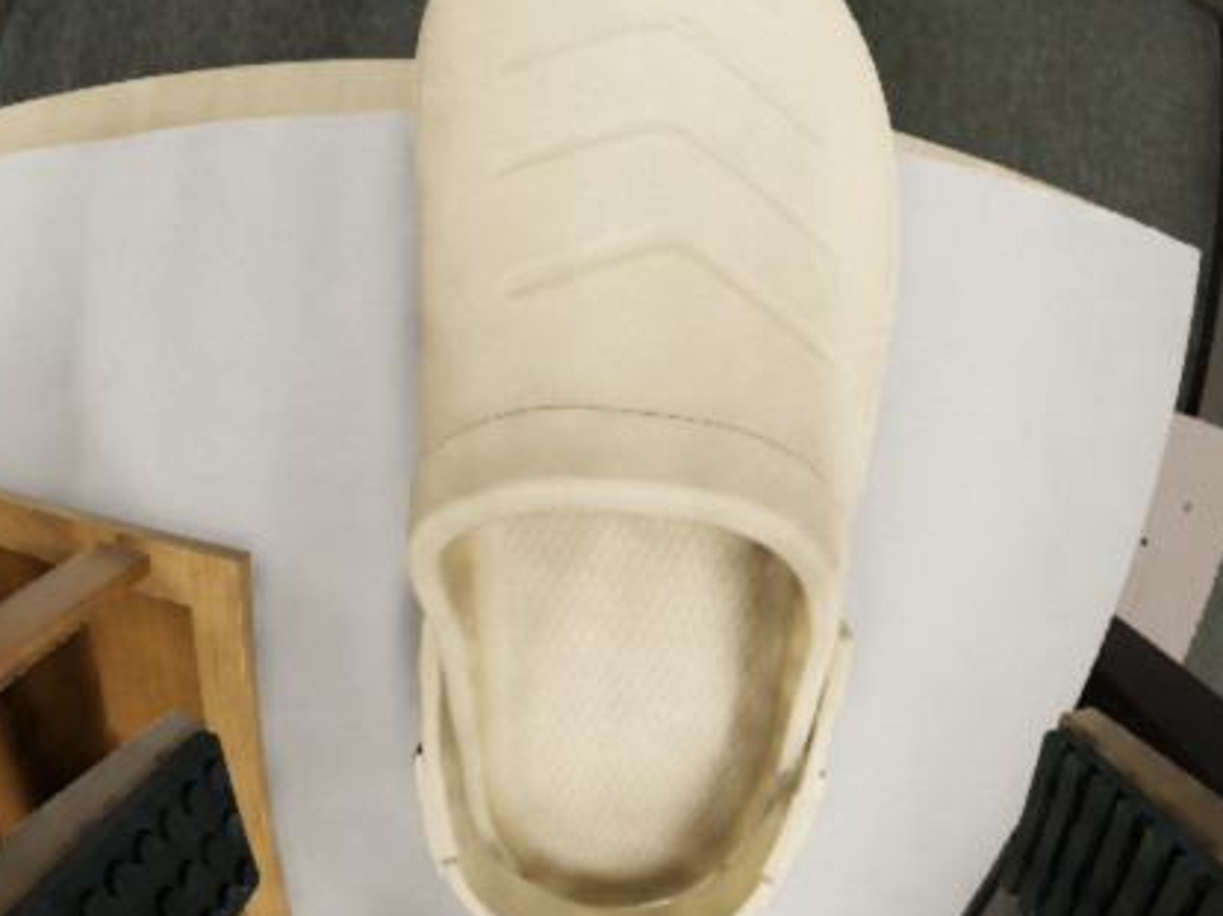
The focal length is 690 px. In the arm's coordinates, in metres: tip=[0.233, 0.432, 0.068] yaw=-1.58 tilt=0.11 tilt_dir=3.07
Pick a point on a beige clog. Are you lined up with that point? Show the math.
Beige clog: at (705, 284)
Where the gripper would land: (630, 509)
Gap right in the image ~ 0.012 m
Gap up in the image ~ 0.049 m
Image right, in the arm's axes = (cos(yaw), sin(yaw)) = (cos(-1.58), sin(-1.58)) = (-0.009, -1.000)
Image up, in the arm's axes = (-sin(yaw), cos(yaw)) = (1.000, -0.009)
Move = gap right * image right + gap up * image up = 0.012 * (-0.009, -1.000) + 0.049 * (1.000, -0.009) = (0.049, -0.012) m
Target = tip + move = (0.233, 0.432) + (0.049, -0.012) = (0.282, 0.420) m
Length of the move = sqrt(0.049**2 + (-0.012)**2) = 0.050 m
Lined up (within 0.02 m)? 0.050 >= 0.02, so no
